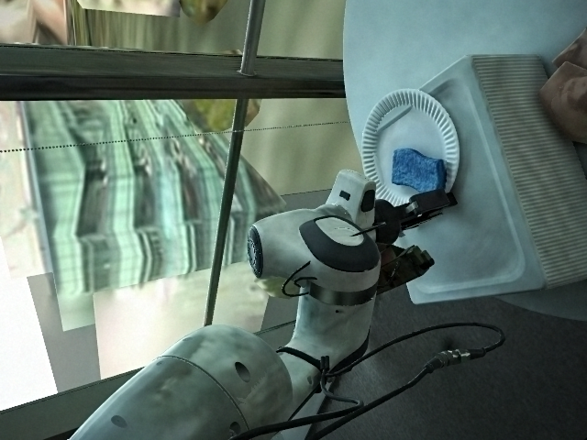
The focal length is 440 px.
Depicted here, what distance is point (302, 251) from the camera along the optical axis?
0.52 meters

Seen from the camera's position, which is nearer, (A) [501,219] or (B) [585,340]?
(A) [501,219]

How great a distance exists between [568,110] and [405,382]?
1.87m

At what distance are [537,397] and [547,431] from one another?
0.404ft

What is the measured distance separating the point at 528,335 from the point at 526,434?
0.40 m

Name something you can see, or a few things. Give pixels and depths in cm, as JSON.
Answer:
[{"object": "blue sponge", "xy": [416, 176], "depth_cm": 73.9}]

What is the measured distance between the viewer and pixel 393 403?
7.638 ft

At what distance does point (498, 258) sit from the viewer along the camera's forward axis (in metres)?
0.65

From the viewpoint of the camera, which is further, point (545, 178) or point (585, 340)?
point (585, 340)

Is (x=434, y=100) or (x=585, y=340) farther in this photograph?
(x=585, y=340)

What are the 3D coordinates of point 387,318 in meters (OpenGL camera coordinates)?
(0.488, -0.512, -2.272)

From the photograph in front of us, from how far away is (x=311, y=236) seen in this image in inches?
20.60

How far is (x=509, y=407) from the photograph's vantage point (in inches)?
67.86

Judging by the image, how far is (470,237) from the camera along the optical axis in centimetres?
68.7

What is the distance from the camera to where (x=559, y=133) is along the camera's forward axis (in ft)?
2.22

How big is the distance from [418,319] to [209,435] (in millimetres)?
1940

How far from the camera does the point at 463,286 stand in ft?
2.33

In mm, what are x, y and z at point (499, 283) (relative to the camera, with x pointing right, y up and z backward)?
(306, -95, -650)
